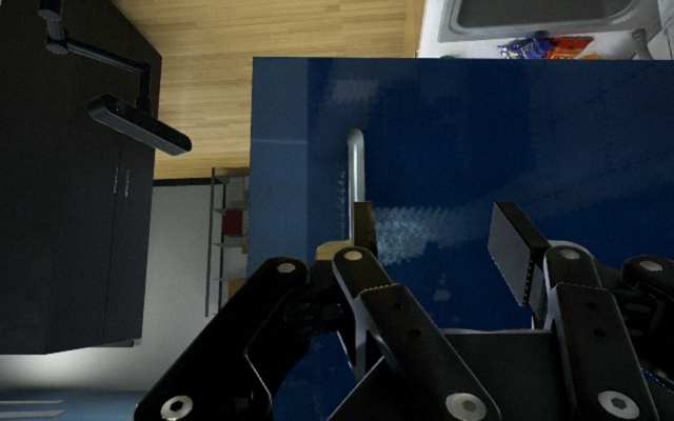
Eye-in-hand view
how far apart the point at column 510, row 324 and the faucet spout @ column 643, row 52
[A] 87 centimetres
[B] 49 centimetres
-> [A] 87 centimetres
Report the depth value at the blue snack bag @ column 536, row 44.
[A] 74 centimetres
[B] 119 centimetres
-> [B] 119 centimetres
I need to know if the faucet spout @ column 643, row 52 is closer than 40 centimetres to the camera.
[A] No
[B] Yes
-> [A] No
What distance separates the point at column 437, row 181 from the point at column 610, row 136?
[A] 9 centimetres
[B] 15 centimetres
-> [A] 9 centimetres
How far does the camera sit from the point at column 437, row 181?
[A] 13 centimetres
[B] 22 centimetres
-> [B] 22 centimetres
